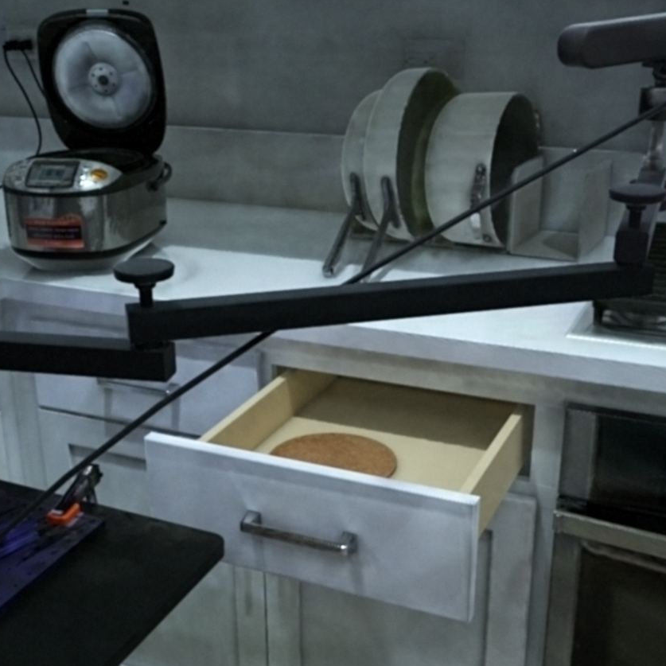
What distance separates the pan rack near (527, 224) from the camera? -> 1.93 metres
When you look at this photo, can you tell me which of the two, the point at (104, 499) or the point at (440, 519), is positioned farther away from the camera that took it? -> the point at (104, 499)
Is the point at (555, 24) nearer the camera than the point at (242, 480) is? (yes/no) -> no
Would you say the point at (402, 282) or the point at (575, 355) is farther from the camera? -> the point at (575, 355)
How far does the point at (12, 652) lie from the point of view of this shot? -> 1.03 metres
